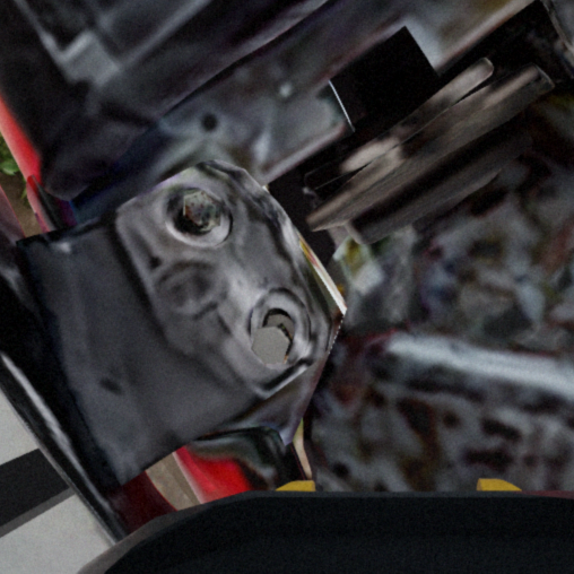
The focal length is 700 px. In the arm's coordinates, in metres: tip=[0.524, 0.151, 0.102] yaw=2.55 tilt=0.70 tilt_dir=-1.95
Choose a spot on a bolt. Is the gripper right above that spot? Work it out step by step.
Bolt: pixel (280, 341)
Where the gripper would land: (446, 377)
Gap right in the image ≈ -0.039 m
Gap up in the image ≈ 0.015 m
Image right, in the arm's axes = (cos(yaw), sin(yaw)) = (cos(2.55), sin(2.55)) = (-0.830, 0.558)
Image up, in the arm's axes = (-sin(yaw), cos(yaw)) = (-0.558, -0.830)
Move = gap right × image right + gap up × image up = -0.039 × (-0.830, 0.558) + 0.015 × (-0.558, -0.830) = (0.024, -0.034) m
Goal = tip + move = (0.524, 0.151) + (0.024, -0.034) = (0.548, 0.117) m
Distance to move = √(0.024² + (-0.034)²) = 0.042 m
Lined up (within 0.02 m)? 0.042 ≥ 0.02, so no
